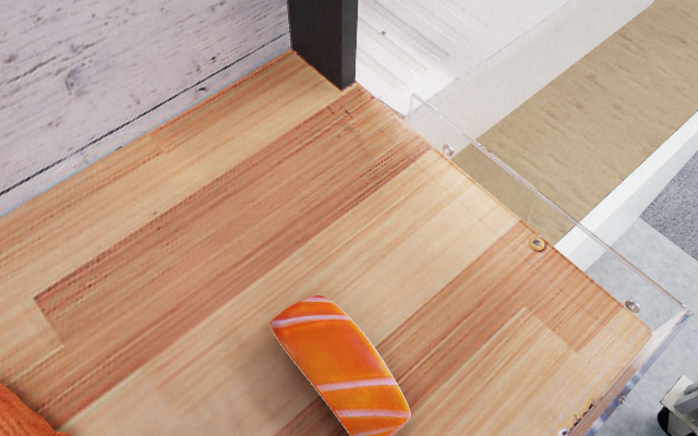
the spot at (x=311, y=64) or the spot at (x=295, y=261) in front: the spot at (x=295, y=261)
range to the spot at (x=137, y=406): 23.6 cm
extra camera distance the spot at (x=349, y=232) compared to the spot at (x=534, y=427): 4.6 cm
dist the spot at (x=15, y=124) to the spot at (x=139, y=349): 11.4 cm
